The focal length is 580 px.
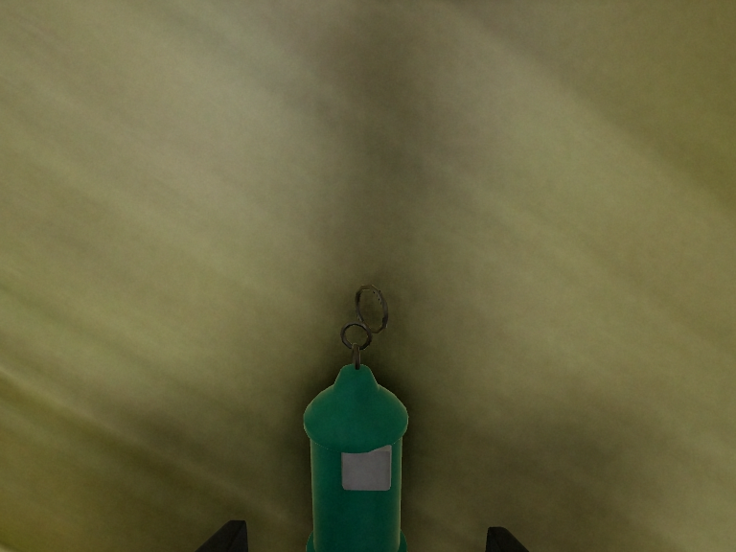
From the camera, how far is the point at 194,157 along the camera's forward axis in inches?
3.81

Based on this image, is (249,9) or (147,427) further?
(147,427)

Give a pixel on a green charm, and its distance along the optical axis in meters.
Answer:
(341, 432), 0.092 meters

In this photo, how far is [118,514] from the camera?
0.396ft

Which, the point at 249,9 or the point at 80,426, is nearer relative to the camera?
the point at 249,9

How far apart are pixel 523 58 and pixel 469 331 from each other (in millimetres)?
47

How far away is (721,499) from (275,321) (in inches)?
3.77

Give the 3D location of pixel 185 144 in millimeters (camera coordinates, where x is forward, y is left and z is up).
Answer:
(96, 30, 22)

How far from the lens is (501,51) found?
0.091m

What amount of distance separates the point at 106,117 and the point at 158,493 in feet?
0.244

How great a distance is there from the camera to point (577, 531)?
120 millimetres

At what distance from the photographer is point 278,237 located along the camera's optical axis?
101 mm

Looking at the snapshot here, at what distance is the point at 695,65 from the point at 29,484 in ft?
0.475

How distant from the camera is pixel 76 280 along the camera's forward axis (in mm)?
104

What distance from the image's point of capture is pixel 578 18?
3.50 inches

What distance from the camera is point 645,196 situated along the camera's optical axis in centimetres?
9.7

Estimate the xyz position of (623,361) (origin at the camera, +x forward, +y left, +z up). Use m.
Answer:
(0.107, -0.047, -0.016)
